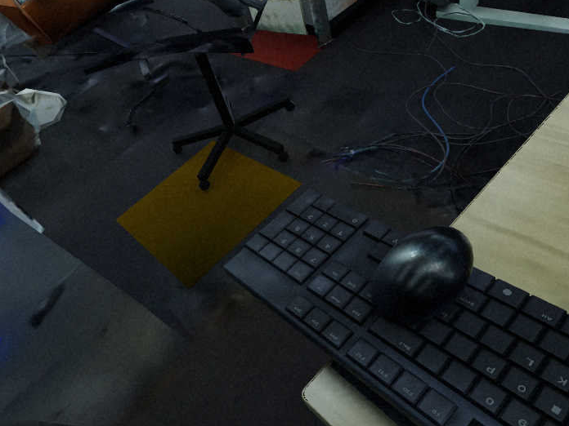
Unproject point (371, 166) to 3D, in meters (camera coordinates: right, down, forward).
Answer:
(0.321, -0.172, 1.630)

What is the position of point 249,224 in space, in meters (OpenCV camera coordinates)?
(-0.134, 0.046, 1.585)

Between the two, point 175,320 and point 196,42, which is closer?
point 175,320

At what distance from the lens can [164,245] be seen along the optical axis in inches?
64.03

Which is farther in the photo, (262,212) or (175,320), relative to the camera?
(262,212)

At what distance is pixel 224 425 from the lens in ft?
3.651

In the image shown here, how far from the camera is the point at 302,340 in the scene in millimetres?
1225

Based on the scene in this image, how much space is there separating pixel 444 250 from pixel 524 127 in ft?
4.849

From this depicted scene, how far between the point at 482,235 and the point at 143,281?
132.9 centimetres

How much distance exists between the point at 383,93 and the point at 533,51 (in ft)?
1.963

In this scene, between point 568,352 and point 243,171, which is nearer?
point 568,352

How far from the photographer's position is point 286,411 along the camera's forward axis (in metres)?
1.101

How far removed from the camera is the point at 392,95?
1.888 m

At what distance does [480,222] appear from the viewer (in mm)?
450

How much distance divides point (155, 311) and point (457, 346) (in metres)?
1.282

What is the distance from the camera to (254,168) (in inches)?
70.80

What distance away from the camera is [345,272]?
1.186 ft
